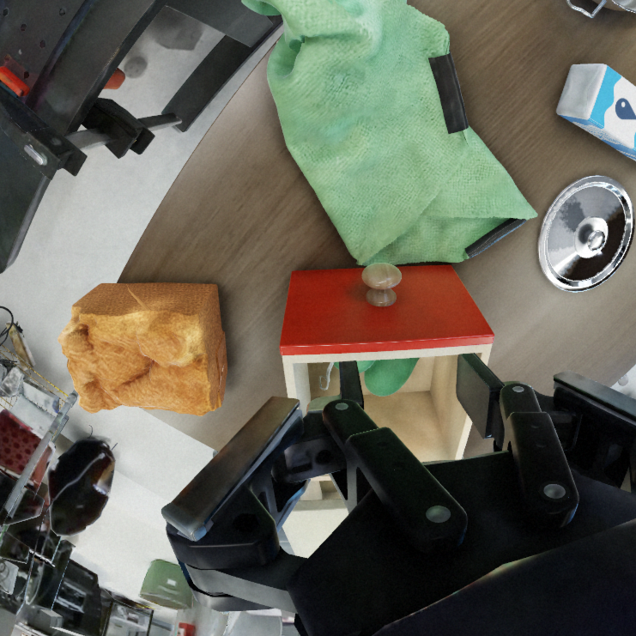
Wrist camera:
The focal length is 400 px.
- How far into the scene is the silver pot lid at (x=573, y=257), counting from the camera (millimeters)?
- I'd estimate 260 millimetres.
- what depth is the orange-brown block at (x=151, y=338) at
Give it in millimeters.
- I'd say 239 millimetres.
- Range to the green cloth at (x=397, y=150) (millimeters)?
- 221 millimetres or so.
